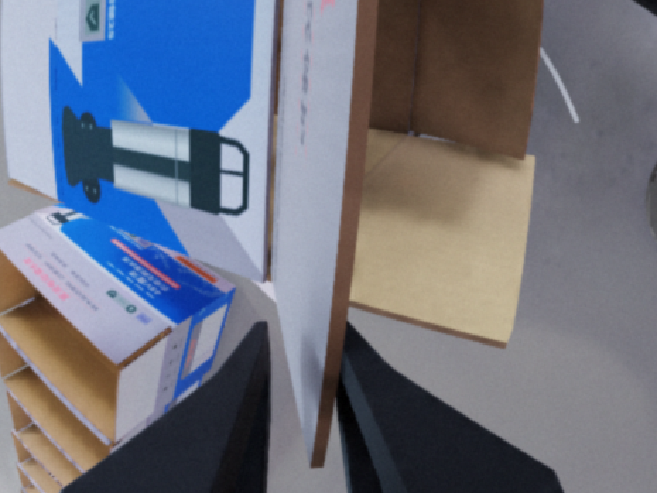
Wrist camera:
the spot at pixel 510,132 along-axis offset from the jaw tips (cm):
20.0
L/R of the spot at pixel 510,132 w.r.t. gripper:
right
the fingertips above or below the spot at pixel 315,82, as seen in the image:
below
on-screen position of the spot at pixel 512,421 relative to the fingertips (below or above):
below
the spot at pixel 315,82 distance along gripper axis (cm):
1.6
